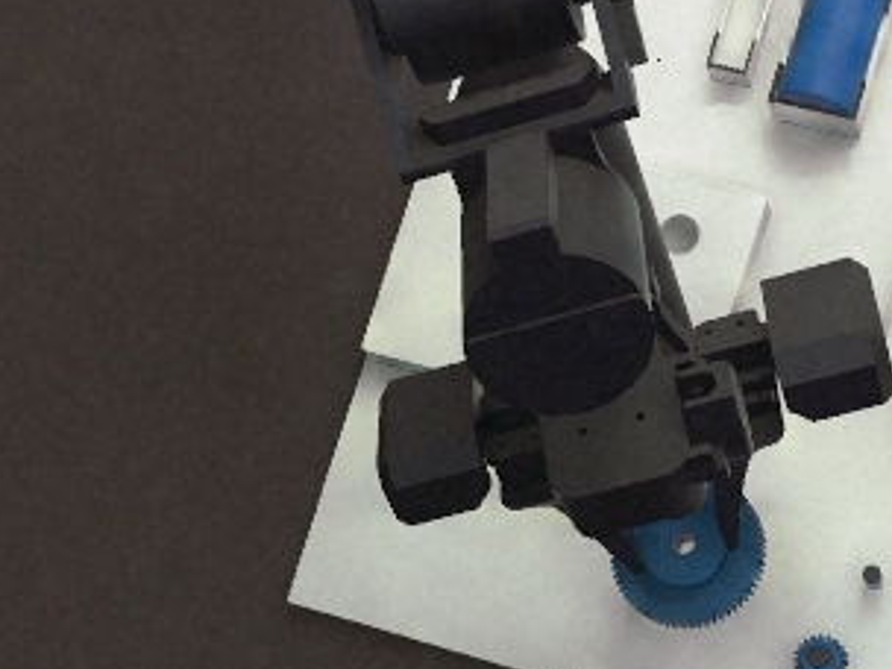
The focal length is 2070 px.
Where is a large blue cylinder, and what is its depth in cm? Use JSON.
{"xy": [823, 51], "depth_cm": 84.6}
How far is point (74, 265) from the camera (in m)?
0.94
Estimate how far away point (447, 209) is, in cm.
88.6
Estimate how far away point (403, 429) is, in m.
0.74
